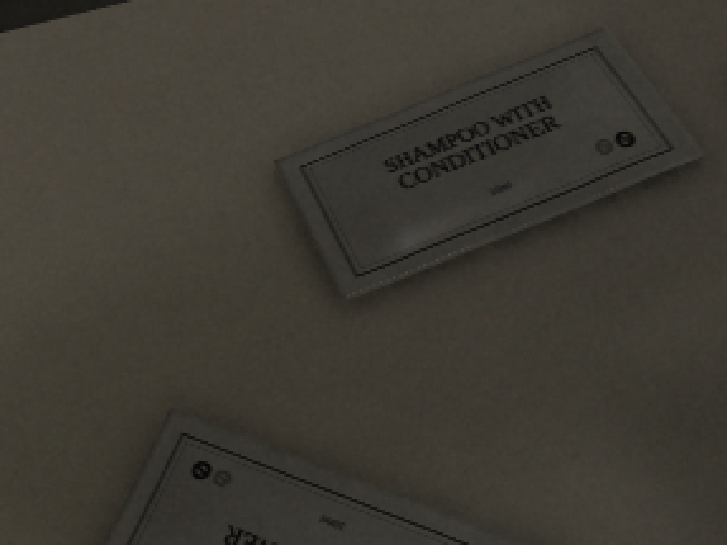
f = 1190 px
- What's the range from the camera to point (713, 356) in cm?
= 28.8
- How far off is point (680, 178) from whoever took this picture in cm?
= 31.2
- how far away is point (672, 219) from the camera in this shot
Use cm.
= 30.6
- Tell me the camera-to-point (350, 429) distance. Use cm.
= 28.4
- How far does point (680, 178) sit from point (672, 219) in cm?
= 1.2
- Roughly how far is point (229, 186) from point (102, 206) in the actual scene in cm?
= 3.5
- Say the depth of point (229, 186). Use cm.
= 32.0
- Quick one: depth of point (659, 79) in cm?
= 32.7
